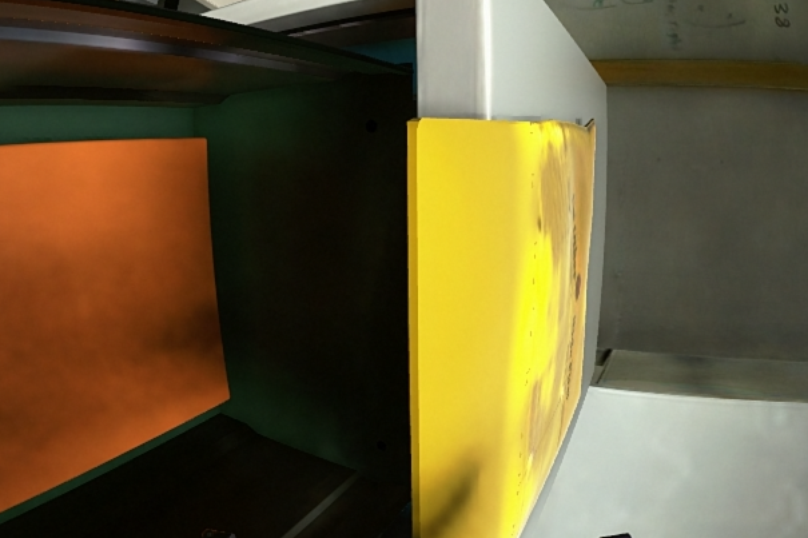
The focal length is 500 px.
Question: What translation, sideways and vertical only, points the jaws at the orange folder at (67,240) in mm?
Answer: 229 mm to the left / 21 mm up.

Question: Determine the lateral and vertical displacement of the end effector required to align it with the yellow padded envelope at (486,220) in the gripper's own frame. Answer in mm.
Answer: 18 mm to the right / 71 mm up.

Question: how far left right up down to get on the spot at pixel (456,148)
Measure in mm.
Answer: 9 mm to the right / 90 mm up.

